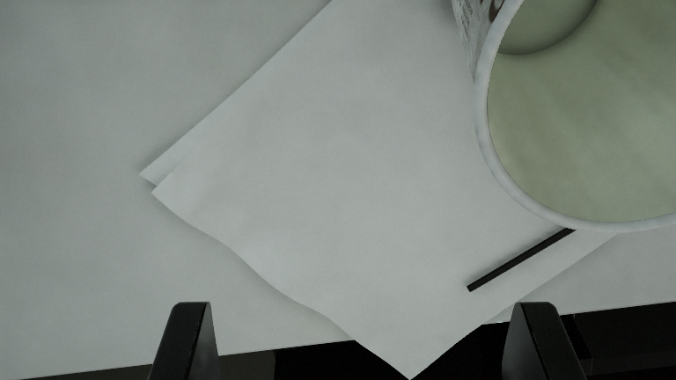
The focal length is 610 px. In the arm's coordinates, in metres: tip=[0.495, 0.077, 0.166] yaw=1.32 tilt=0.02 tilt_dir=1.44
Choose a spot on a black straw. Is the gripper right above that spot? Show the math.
Black straw: at (533, 250)
Where the gripper would land: (339, 57)
Offset right in the picture ≈ 0.099 m
Offset up in the picture ≈ -0.102 m
Picture right, in the arm's axes = (cos(yaw), sin(yaw)) = (cos(1.32), sin(1.32)) = (0.248, 0.969)
Picture up, in the arm's axes = (-sin(yaw), cos(yaw)) = (-0.969, 0.248)
Move = offset right × picture right + offset up × picture up = 0.099 × (0.248, 0.969) + (-0.102) × (-0.969, 0.248) = (0.123, 0.071) m
New position = tip + move = (0.495, 0.077) + (0.123, 0.071) = (0.618, 0.148) m
Length of the move = √(0.123² + 0.071²) = 0.142 m
Lined up (within 0.02 m)? 0.142 ≥ 0.02, so no
